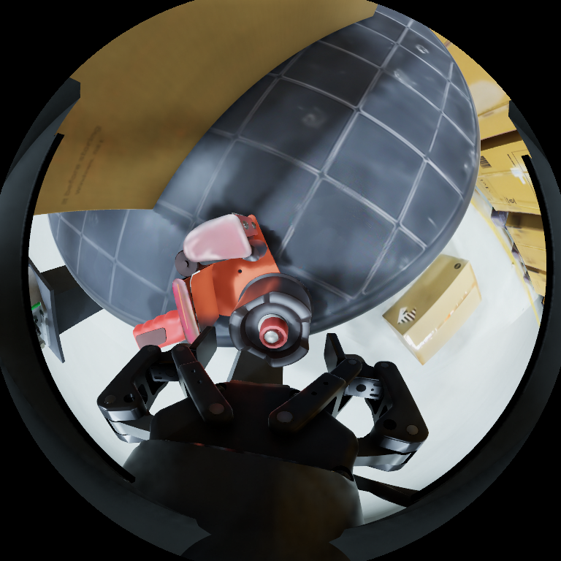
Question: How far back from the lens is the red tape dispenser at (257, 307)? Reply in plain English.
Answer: Roughly 17.0 centimeters.

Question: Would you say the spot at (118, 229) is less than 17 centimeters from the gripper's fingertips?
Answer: no

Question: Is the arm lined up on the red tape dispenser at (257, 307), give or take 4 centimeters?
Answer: yes

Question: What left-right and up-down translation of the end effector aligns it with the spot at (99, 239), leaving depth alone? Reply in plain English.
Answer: Move the gripper 26.2 centimeters to the left and 9.4 centimeters up.

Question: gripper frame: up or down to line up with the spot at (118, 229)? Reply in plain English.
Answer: In the gripper's own frame, pointing straight at the spot at (118, 229) requires the gripper to move up.

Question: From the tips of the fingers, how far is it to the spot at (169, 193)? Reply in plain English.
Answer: 19.0 centimeters, roughly.

